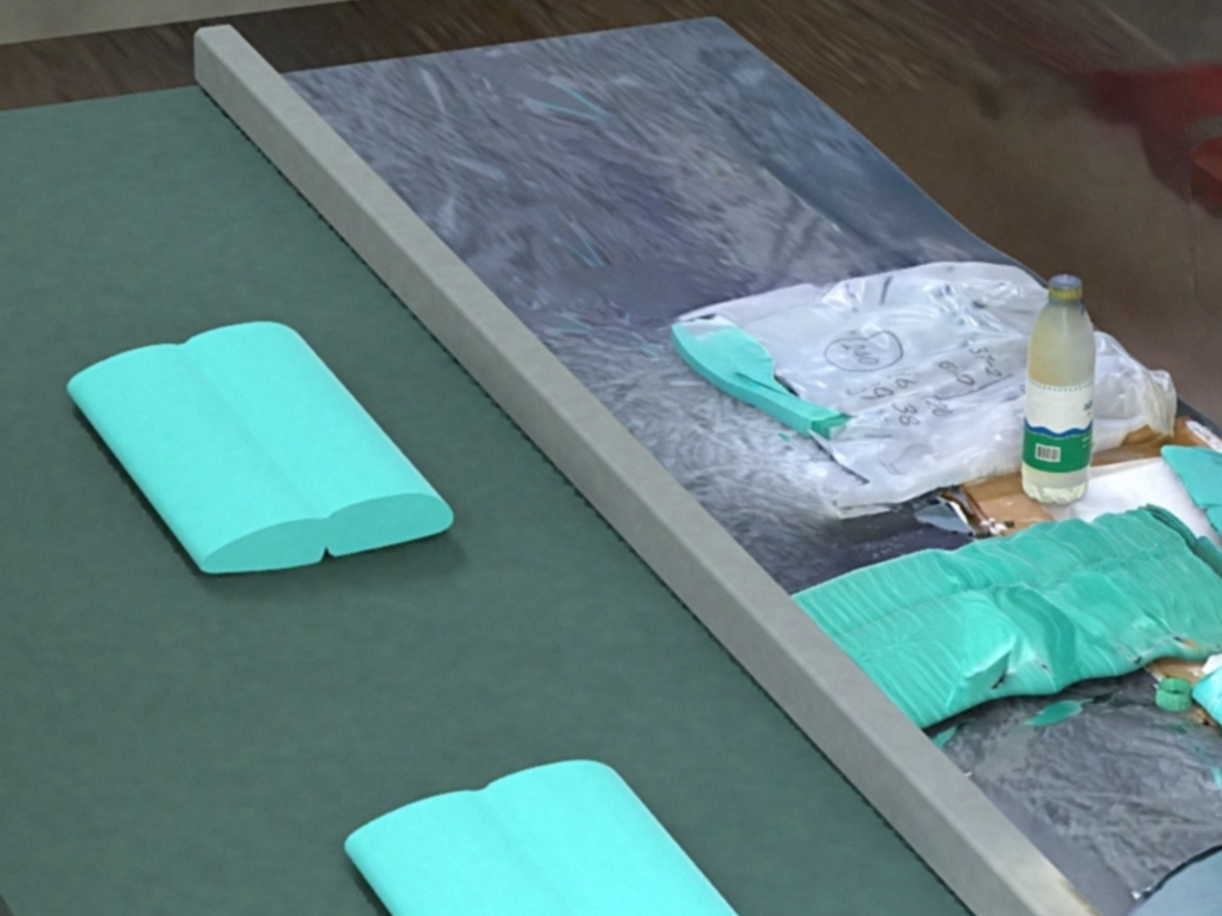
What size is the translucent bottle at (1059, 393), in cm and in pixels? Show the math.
Actual size ≈ 19.6 cm
Edges: (1054, 501), (1064, 303)
Size in the image = √((1064 - 1054)² + (501 - 303)²) = 198 px
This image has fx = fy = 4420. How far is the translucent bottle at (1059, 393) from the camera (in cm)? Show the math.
Depth = focal length · actual size / size in the image = 4420 · 19.6 / 198 = 437.5 cm
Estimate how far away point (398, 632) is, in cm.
394.2
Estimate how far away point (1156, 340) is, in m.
6.365
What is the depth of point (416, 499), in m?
4.052
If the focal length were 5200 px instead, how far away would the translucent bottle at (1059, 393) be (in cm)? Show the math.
Depth = focal length · actual size / size in the image = 5200 · 19.6 / 198 = 514.7 cm
